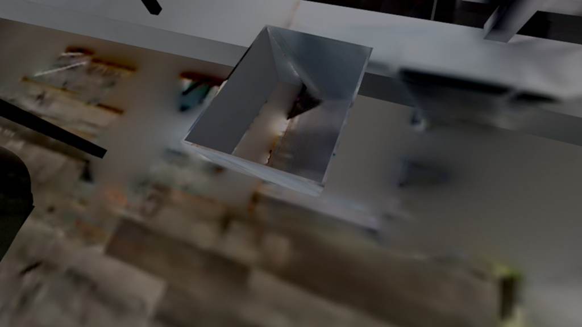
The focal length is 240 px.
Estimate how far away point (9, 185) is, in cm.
59.4
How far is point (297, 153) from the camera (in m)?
0.681
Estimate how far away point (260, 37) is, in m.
0.600
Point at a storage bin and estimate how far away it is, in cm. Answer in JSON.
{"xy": [292, 114], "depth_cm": 72.5}
